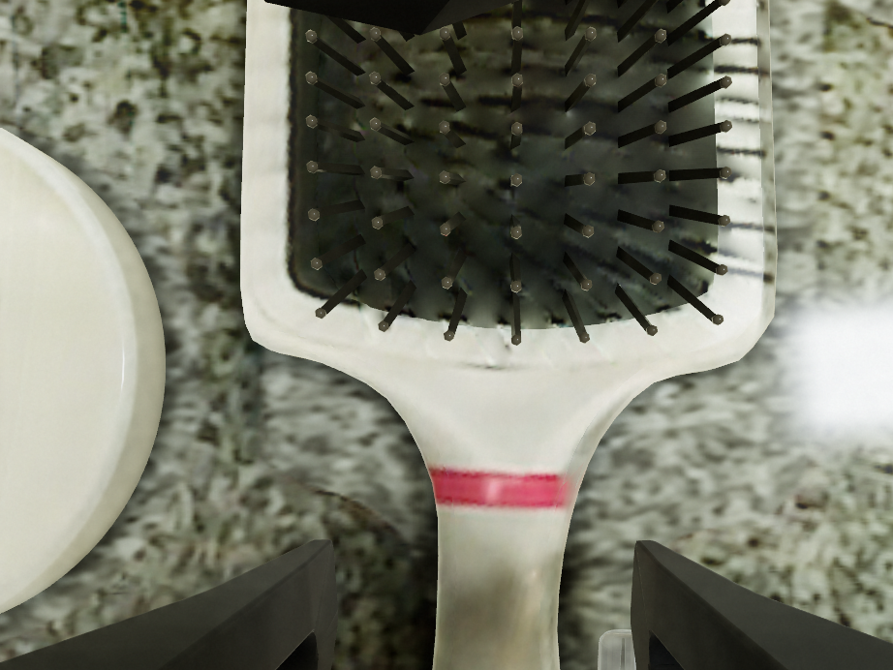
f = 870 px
1. In this image, how far are the gripper's fingertips from pixel x=55, y=231? (in inches) Answer in a sentence.
Measured from the fingertips, pixel x=55, y=231 is 3.3 inches away.
2. How far sideways must you move the gripper to be aligned with pixel x=250, y=317? (in inches) Answer in a sentence.
To be in line with pixel x=250, y=317, the fingertips should slide 1.4 inches to the left.
3. Sideways, where's pixel x=709, y=318 compared to the fingertips? (in inches) Answer in a sentence.
The left/right gap between the gripper fingers and pixel x=709, y=318 measures 1.2 inches to the right.
4. In gripper-forward terms, how far away is pixel x=250, y=317 from the tips? (in inches) Answer in a sentence.
Looking down the gripper's axis, the fingertips are behind pixel x=250, y=317 by 0.8 inches.
5. How far up or down in the gripper frame must the TCP shift to be aligned with pixel x=709, y=318? (in inches) Answer in a sentence.
The vertical component of pixel x=709, y=318's offset from the gripper axis, in the wrist image, is 1.5 inches up.
6. By how much should the gripper move forward to bring its tips level with pixel x=709, y=318? (in inches) Answer in a sentence.
The along-axis distance from the fingertips to pixel x=709, y=318 works out to 0.3 inches.
